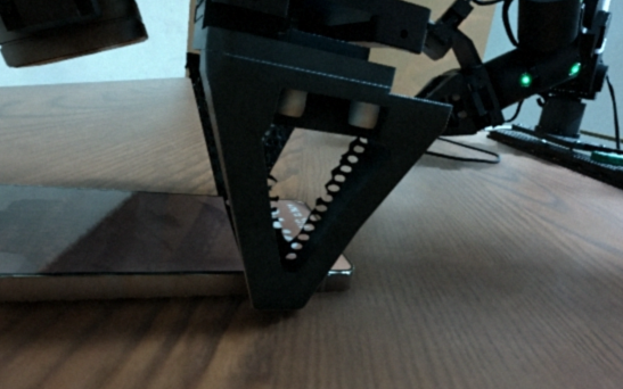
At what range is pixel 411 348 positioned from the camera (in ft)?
0.443

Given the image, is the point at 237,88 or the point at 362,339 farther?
the point at 362,339

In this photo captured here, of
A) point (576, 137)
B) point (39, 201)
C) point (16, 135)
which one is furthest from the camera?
point (576, 137)

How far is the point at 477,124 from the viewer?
44.7 cm

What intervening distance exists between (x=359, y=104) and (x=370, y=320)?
0.251 feet

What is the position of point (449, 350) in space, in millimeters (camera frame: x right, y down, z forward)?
(43, 49, 137)

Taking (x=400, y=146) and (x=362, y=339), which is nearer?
(x=400, y=146)

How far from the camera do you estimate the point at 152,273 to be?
13.8 cm

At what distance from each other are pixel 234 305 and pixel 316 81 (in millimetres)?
81

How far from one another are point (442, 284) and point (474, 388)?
62 millimetres

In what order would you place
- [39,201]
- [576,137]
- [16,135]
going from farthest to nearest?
1. [576,137]
2. [16,135]
3. [39,201]

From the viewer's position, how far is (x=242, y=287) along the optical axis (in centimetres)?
14.8

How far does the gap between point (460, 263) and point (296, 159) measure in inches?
7.84

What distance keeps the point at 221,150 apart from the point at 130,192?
0.107 metres

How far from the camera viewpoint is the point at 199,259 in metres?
0.150

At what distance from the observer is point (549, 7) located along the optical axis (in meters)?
0.378

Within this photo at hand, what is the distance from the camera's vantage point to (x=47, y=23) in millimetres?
118

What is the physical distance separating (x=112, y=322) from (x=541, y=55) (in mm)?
468

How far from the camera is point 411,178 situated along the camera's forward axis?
14.89 inches

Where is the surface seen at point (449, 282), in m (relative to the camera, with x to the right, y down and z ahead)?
(0.059, 0.037, 0.184)

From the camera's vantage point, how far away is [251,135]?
0.104 meters

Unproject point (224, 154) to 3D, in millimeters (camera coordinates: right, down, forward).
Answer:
(-21, -10, 106)

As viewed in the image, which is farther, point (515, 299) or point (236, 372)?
point (515, 299)
